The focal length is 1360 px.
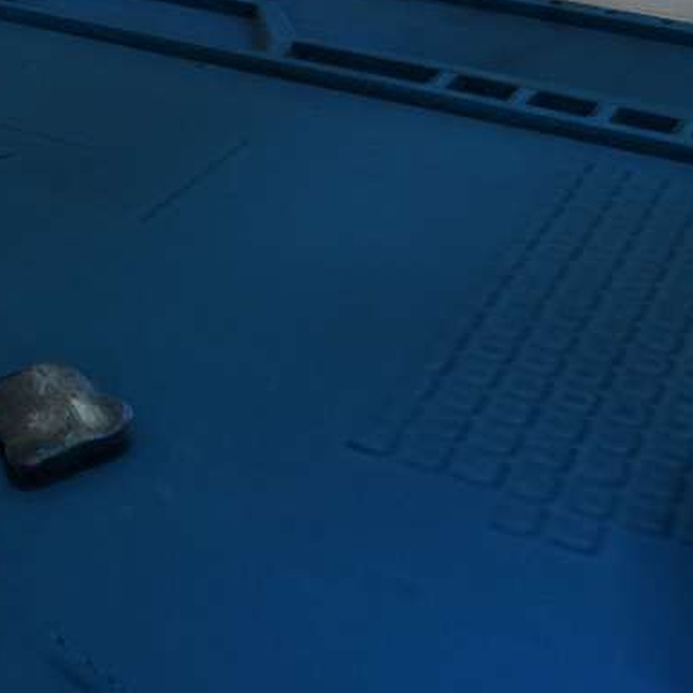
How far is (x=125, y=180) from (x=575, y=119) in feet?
0.340

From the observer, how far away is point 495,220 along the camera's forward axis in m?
0.273

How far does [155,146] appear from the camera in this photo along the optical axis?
0.295 meters

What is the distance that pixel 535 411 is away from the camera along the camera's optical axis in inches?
8.42

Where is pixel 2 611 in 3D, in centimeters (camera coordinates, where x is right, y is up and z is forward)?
(-4.3, -3.3, 16.9)

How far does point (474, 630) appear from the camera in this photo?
6.69 inches

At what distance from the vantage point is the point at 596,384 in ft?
0.727

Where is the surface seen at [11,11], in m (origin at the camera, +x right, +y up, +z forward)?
(-0.087, 0.087, 0.358)

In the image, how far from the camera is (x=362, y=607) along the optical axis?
0.173 metres

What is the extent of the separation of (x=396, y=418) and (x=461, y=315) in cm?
3.5

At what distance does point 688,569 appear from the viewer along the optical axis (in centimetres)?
18.2

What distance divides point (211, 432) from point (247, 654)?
0.156ft

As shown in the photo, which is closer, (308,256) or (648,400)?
(648,400)

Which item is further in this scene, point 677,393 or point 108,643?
point 677,393

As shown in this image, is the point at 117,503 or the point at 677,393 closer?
the point at 117,503

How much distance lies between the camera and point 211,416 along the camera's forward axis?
20.8 cm

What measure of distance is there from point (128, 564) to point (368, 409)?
0.165 ft

